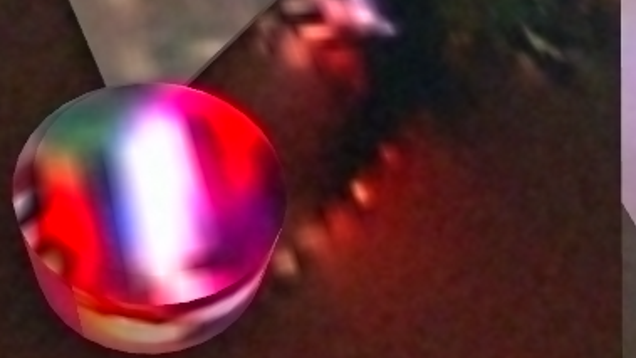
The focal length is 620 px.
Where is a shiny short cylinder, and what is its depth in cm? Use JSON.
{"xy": [203, 192], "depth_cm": 10.0}
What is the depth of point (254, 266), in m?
0.099
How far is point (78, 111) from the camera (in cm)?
10.2
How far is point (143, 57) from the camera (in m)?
0.144
